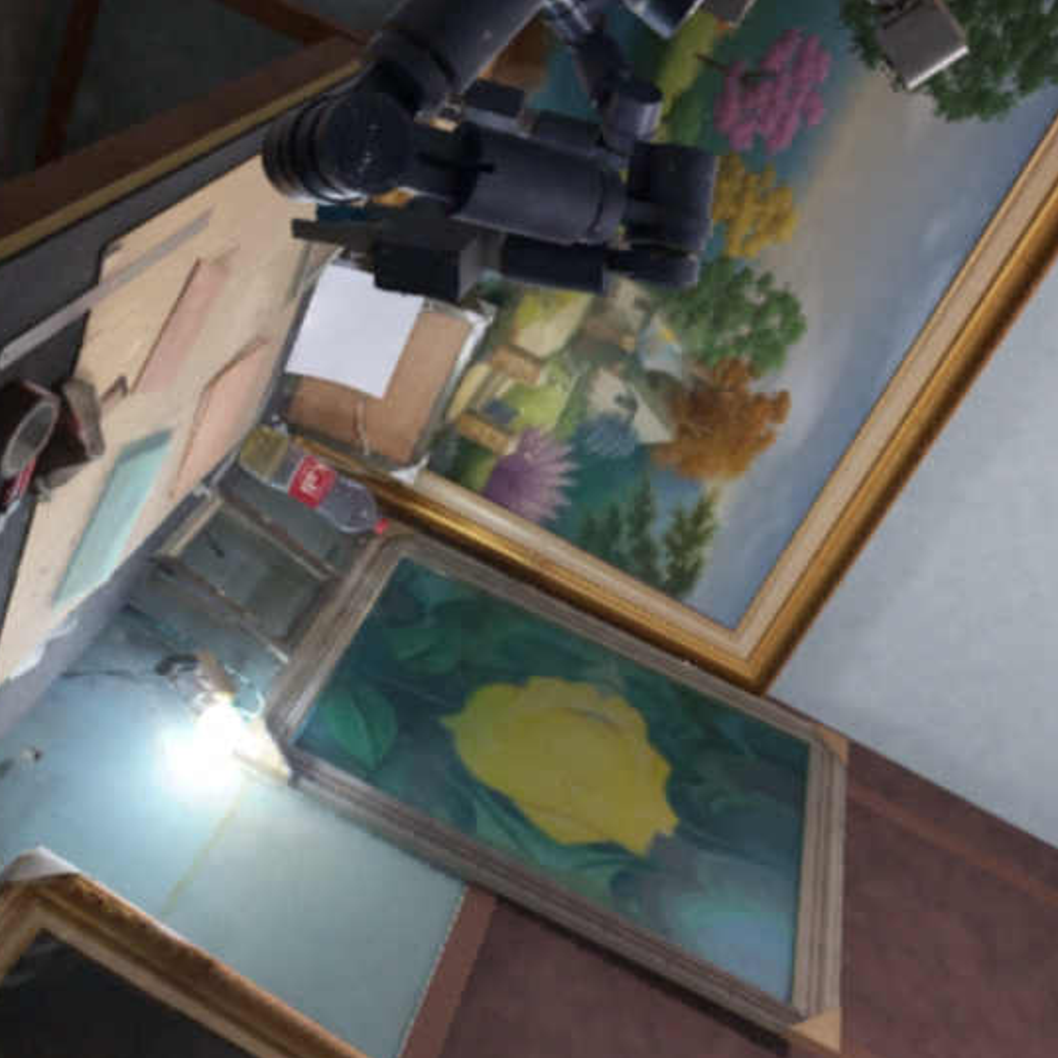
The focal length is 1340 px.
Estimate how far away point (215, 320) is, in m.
1.968
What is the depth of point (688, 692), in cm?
263.2
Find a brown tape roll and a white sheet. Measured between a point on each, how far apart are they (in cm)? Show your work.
Brown tape roll: pixel (16, 414), depth ≈ 137.6 cm
White sheet: pixel (371, 343), depth ≈ 256.6 cm
Offset in the image plane ≈ 26.7 cm
Depth offset = 256.6 - 137.6 = 119.0 cm
Straight-line distance = √(offset in the image plane² + depth offset²) = √(26.7² + 119.0²) = 122.0 cm
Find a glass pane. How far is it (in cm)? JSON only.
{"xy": [109, 515], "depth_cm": 188.6}
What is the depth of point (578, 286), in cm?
109.3
